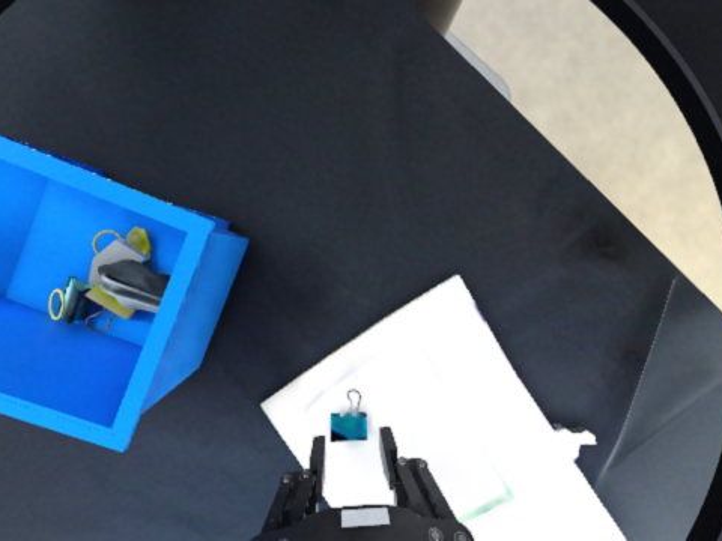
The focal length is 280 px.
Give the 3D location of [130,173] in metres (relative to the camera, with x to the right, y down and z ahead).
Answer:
(-0.159, -0.067, 0.192)

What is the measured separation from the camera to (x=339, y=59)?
0.653ft

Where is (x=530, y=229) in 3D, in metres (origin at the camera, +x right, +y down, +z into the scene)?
(0.129, -0.032, 0.217)

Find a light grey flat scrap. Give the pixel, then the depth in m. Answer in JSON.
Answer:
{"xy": [112, 256], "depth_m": 0.183}

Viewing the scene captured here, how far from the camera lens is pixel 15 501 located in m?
0.197

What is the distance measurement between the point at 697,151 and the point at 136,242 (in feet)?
5.381

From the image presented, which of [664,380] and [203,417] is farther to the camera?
[664,380]

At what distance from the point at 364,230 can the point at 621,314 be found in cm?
21.6

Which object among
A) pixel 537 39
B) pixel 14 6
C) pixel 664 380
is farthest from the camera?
pixel 537 39

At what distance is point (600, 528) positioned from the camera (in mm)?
224

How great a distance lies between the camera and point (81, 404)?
131 millimetres

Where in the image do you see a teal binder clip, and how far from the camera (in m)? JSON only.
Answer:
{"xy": [74, 298], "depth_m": 0.177}

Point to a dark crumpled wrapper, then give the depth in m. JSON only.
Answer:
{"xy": [142, 292], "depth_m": 0.179}

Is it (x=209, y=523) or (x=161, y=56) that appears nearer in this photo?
(x=161, y=56)

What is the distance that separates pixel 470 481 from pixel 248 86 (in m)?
0.332

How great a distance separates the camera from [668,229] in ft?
3.381

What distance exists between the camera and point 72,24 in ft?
0.603

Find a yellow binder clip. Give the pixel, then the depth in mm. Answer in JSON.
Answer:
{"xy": [104, 296], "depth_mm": 178}

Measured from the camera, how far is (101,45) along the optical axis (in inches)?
7.32

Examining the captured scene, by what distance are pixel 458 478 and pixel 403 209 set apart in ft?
0.682

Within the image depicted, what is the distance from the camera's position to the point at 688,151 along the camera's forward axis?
3.347 feet
